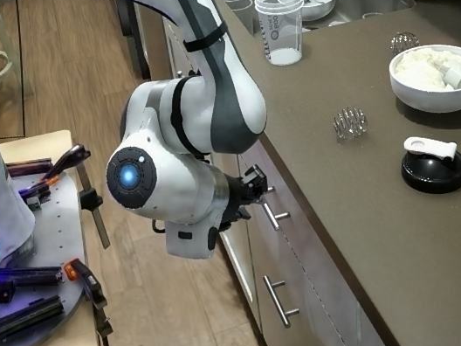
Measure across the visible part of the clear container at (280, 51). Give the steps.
Real size ≈ 8.0 cm
Edges: (260, 25), (302, 25)
Apparent size = 302 − 260 = 42 px
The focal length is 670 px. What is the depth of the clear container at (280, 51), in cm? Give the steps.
Depth = focal length × real size ÷ apparent size = 670 × 8.0 ÷ 42 = 127.6 cm
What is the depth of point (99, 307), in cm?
93.9
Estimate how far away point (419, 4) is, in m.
1.521
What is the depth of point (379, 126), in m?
1.108
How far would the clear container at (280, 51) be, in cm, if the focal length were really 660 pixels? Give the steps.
Depth = focal length × real size ÷ apparent size = 660 × 8.0 ÷ 42 = 125.7 cm
